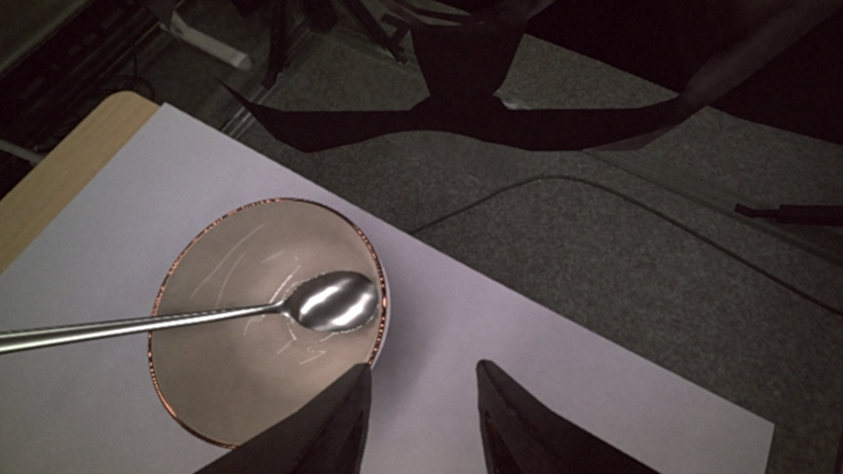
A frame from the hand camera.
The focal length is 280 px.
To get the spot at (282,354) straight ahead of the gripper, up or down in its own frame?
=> Down.
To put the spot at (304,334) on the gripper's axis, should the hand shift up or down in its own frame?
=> Down.
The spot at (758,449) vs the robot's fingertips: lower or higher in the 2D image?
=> Lower.
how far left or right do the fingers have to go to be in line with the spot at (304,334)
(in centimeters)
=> 7.8 cm left.
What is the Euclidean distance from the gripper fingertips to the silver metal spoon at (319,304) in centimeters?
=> 9.6 cm.
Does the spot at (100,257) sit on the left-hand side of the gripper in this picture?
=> Yep.
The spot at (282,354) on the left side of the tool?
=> Yep.
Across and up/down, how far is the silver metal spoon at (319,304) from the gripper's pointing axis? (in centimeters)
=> 6.2 cm left / 1.1 cm down.
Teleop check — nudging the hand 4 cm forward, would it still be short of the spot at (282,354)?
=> Yep.
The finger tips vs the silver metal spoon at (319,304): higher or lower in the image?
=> Lower.
